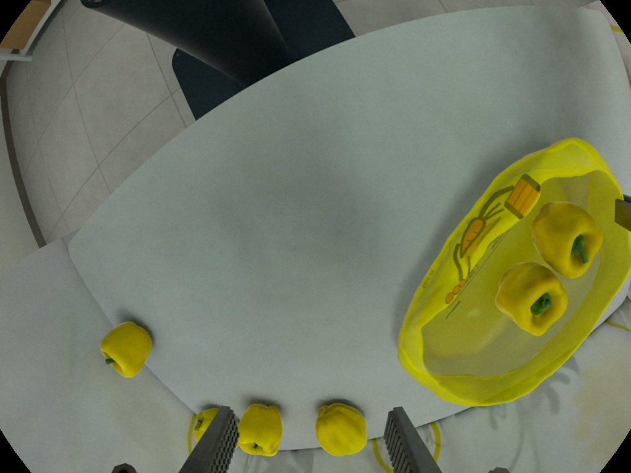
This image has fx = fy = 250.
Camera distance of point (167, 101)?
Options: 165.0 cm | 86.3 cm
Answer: 86.3 cm
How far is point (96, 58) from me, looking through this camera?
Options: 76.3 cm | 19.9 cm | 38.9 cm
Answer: 76.3 cm
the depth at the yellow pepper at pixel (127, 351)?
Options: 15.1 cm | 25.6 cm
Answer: 25.6 cm
